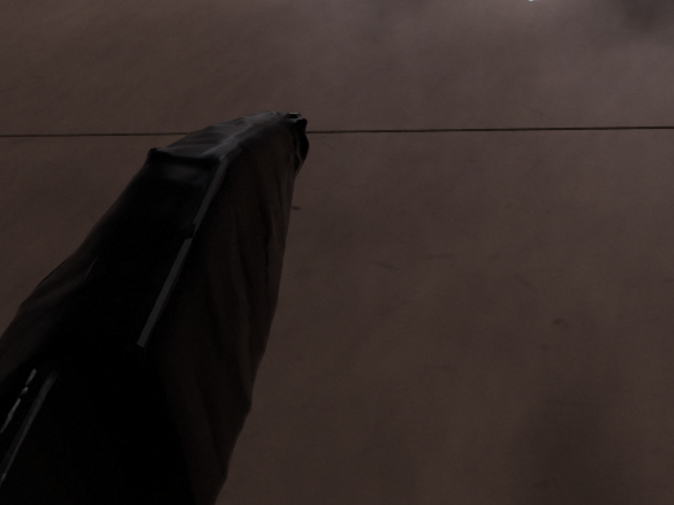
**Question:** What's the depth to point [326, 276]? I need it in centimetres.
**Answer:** Roughly 22.8cm

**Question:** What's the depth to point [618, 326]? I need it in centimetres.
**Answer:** Roughly 19.0cm

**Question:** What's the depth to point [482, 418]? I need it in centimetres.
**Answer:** Roughly 17.9cm

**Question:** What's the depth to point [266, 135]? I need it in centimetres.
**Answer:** Roughly 9.3cm

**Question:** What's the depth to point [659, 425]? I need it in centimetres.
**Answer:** Roughly 16.6cm

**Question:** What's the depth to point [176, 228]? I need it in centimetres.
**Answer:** Roughly 7.1cm

